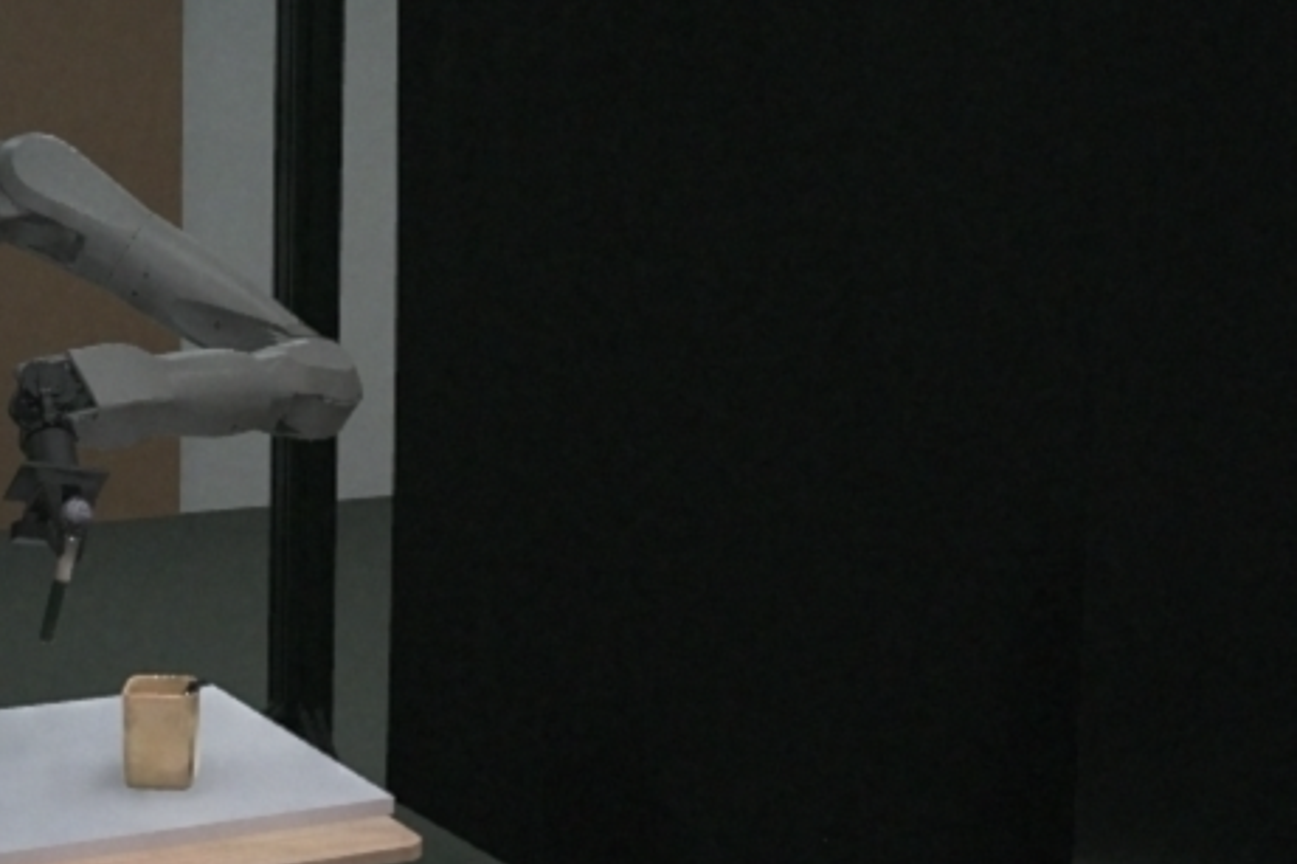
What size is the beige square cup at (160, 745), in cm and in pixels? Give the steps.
Physical size ~ 13.2 cm
Edge pixels: (160, 676), (160, 790)
Size in pixels = 790 - 676 = 114 px
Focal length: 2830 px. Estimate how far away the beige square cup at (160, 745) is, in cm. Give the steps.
Distance from the camera = focal length * physical size / size in pixels = 2830 * 13.2 / 114 = 327.7 cm
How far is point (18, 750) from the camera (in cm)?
323.8
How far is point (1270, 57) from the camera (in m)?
2.45
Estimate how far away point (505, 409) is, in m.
4.78
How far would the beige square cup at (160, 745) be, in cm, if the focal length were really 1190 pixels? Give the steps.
Distance from the camera = focal length * physical size / size in pixels = 1190 * 13.2 / 114 = 137.8 cm
